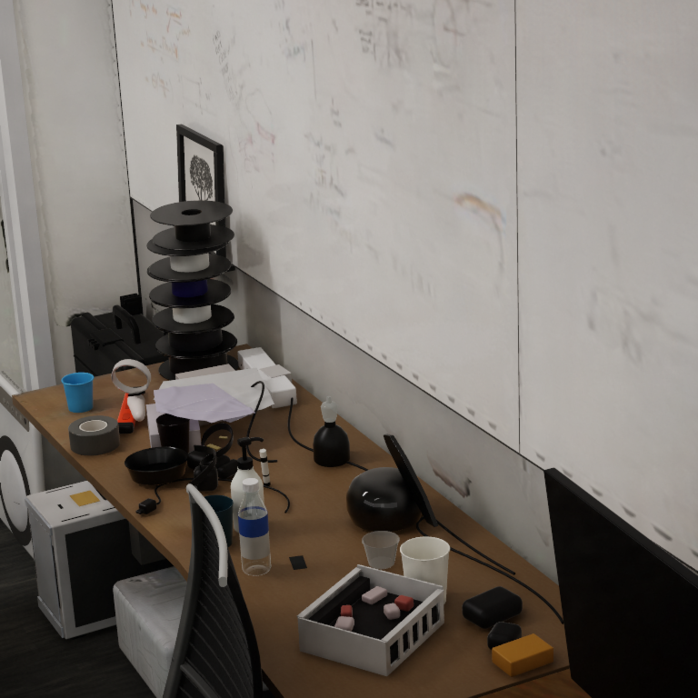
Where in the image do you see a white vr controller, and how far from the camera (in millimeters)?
[137,408], 4064 millimeters

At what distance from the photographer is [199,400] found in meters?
3.993

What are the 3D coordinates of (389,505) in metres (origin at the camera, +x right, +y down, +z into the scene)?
(0.080, 0.311, 3.504)

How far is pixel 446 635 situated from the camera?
10.358ft

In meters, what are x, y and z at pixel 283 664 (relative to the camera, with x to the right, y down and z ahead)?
(-0.115, 0.552, 3.090)

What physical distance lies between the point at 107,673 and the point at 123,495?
84.8 centimetres

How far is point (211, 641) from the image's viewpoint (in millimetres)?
3230

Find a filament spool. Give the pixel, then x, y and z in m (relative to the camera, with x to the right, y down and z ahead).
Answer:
[190, 218], at (-0.381, -0.313, 4.248)

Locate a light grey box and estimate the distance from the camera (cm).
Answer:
[367,650], 304.1 cm

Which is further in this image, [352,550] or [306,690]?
[352,550]

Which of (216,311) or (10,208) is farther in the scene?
(10,208)

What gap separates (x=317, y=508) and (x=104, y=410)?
0.761m

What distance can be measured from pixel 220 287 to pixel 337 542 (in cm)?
104.4

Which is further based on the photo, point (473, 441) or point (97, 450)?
point (97, 450)

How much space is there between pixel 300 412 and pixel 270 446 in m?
0.197

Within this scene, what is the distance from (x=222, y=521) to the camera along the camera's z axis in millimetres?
3471

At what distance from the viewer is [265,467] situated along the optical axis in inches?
146.97

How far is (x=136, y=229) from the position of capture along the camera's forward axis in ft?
17.049

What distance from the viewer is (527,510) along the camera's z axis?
3433mm

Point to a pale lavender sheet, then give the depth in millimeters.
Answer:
(214, 406), 3948 millimeters

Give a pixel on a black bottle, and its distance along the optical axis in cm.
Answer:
(326, 445), 381.5 cm

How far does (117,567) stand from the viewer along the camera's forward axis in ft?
14.967
